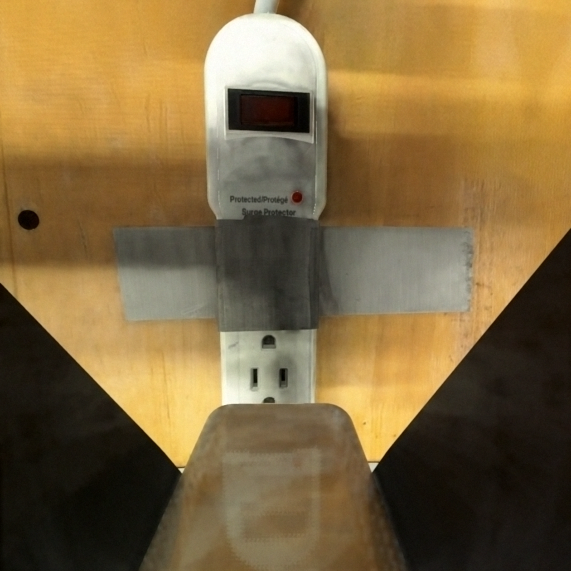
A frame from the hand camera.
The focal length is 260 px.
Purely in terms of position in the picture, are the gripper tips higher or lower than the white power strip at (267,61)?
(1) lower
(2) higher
1
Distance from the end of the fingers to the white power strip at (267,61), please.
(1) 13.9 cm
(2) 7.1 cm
1
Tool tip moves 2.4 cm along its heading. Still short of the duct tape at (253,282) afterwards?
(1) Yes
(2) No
1
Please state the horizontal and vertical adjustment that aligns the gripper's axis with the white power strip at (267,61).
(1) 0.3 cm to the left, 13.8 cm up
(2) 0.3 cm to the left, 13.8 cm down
1
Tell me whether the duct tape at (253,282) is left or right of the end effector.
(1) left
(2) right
1
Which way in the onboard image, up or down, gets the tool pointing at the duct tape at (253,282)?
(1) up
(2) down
1
